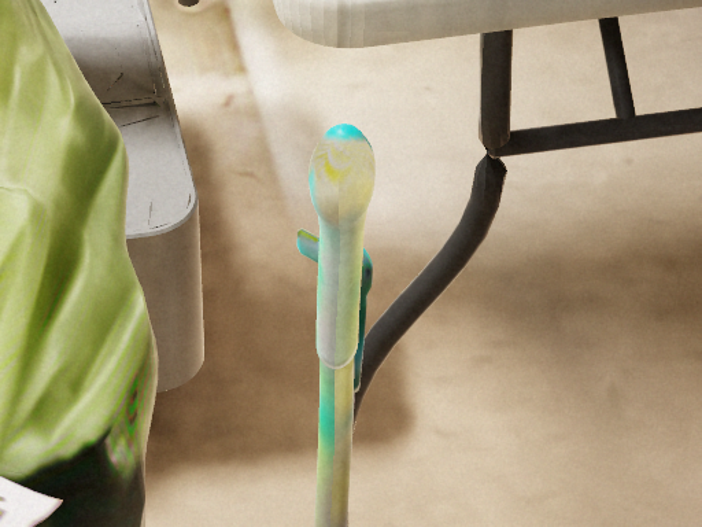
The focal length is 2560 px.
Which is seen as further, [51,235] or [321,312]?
[51,235]

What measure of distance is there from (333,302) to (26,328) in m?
0.191

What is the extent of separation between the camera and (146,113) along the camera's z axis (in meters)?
2.314

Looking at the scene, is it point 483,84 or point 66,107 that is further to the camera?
point 483,84

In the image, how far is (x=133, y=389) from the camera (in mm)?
1510

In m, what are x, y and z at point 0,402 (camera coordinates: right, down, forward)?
(-0.197, 0.078, 1.439)

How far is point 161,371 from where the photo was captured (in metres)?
2.295

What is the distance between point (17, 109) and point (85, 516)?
243mm

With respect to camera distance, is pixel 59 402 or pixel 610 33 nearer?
pixel 59 402

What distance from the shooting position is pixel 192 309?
2.277 meters

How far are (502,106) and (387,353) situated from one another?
0.846 ft

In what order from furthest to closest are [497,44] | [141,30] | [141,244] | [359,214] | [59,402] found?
[141,30], [141,244], [497,44], [59,402], [359,214]

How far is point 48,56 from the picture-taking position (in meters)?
1.553

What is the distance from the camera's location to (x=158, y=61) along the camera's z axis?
237.4 cm

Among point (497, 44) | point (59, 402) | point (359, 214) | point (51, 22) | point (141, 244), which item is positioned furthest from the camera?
point (141, 244)

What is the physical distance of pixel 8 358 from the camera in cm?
144.6

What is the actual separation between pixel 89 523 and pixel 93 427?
0.058 meters

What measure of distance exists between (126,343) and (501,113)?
0.533 metres

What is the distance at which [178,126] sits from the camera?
2300 millimetres

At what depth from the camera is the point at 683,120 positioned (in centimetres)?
200.4

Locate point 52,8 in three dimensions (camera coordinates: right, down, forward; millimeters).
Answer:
(-283, -242, 2437)

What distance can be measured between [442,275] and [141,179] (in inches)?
13.03

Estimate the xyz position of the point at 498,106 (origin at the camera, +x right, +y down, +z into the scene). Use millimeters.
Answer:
(112, -119, 1948)
